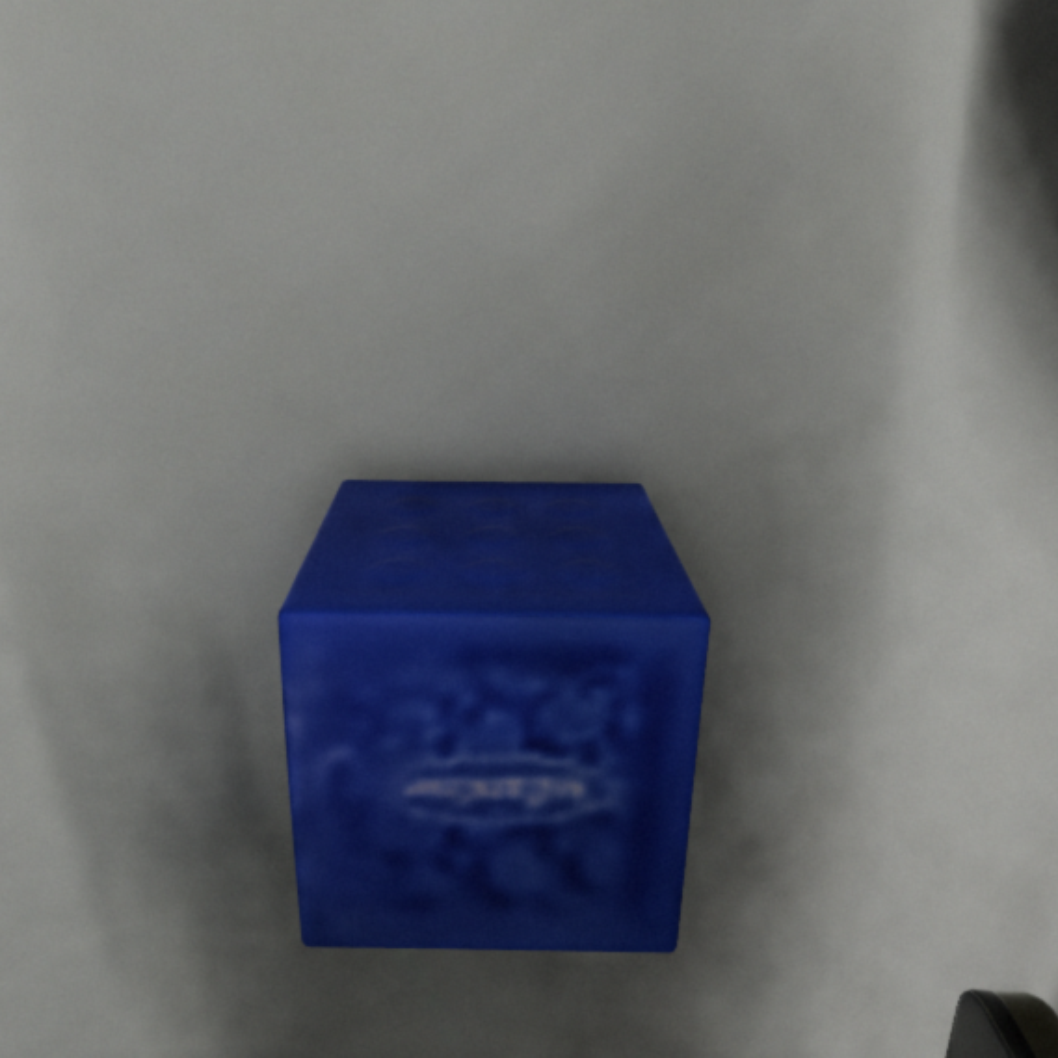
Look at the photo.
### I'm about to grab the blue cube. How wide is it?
5.4 cm

